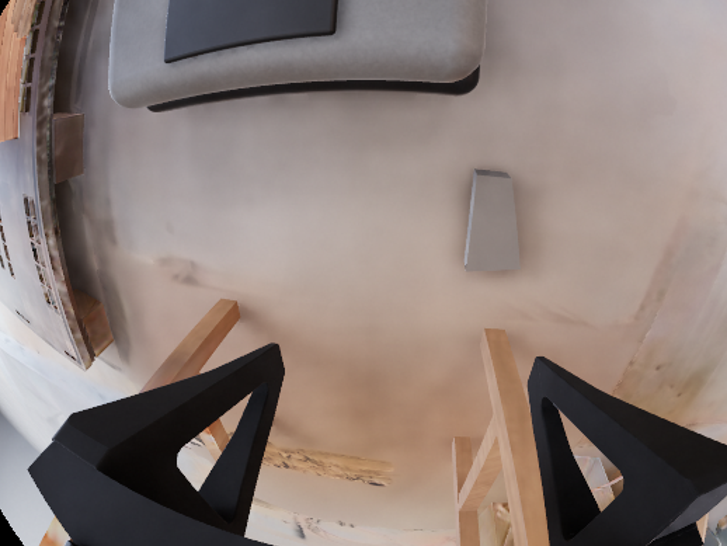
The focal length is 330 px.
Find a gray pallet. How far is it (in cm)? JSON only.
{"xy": [70, 331], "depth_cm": 50.6}
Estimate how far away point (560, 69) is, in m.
0.401
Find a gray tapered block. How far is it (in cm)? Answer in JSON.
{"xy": [494, 214], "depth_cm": 46.5}
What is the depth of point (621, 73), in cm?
39.2
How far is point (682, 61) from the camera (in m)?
0.363
